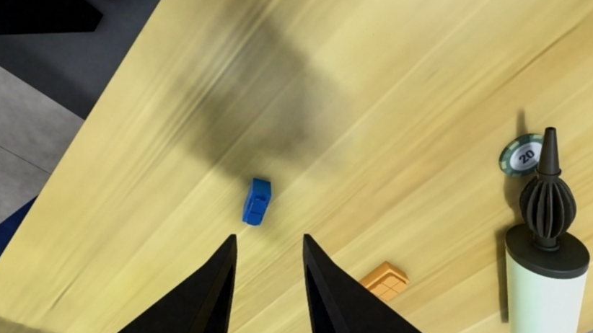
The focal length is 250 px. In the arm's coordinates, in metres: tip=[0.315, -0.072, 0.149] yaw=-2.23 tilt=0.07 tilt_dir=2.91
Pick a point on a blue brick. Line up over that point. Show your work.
Blue brick: at (258, 207)
Spot straight below the gripper: (267, 167)
Gap right in the picture ~ -0.007 m
Gap up in the picture ~ -0.022 m
Picture right, in the arm's axes = (cos(yaw), sin(yaw)) = (cos(-2.23), sin(-2.23)) = (-0.612, -0.790)
Picture up, in the arm's axes = (-sin(yaw), cos(yaw)) = (0.790, -0.612)
Move = gap right * picture right + gap up * picture up = -0.007 * (-0.612, -0.790) + (-0.022) * (0.790, -0.612) = (-0.013, 0.019) m
New position = tip + move = (0.315, -0.072) + (-0.013, 0.019) = (0.302, -0.053) m
Length of the move = sqrt((-0.013)**2 + 0.019**2) = 0.023 m
Lined up to begin with (within 0.02 m)? 0.023 >= 0.02, so no
